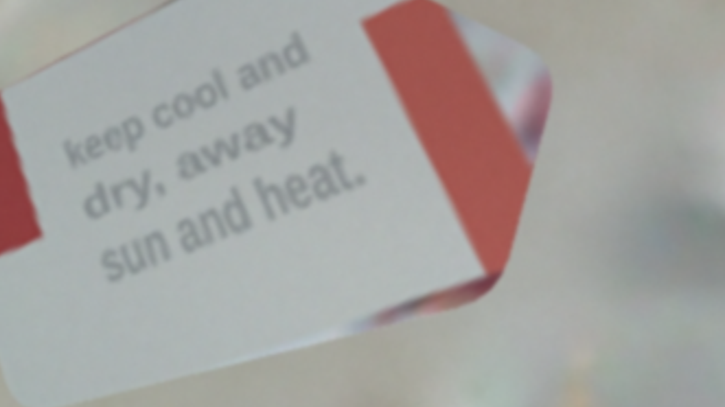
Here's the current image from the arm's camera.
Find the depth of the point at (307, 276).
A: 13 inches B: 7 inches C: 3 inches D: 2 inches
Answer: B
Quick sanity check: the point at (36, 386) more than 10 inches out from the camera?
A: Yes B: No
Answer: B
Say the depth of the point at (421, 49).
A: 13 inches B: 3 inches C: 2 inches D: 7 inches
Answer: D
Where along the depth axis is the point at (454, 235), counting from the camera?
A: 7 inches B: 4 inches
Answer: A
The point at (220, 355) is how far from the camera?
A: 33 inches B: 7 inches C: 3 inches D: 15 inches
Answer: B
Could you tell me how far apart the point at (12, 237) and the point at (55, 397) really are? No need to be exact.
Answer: 1 inch
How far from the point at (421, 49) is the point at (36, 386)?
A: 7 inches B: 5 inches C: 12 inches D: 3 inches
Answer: D
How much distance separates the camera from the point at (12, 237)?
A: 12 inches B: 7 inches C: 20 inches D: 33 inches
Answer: B
